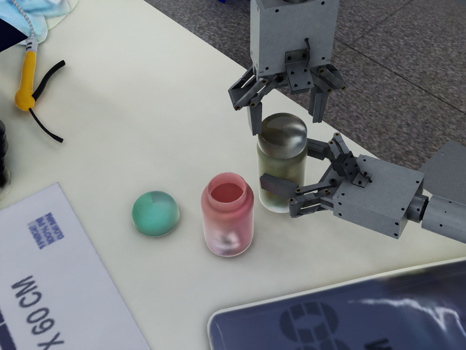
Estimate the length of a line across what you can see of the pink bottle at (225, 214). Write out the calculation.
Physical span: about 7.5 cm
Edges: (202, 214), (253, 214)
Span in the image = 253 - 202 = 51 px
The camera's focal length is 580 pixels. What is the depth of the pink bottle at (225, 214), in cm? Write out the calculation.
Distance = focal length * physical span / span in the image = 580 * 7.5 / 51 = 85.3 cm
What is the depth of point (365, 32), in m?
2.442
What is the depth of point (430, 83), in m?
2.244
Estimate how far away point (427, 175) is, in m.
1.436
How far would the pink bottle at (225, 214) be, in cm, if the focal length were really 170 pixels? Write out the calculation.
Distance = focal length * physical span / span in the image = 170 * 7.5 / 51 = 25.0 cm
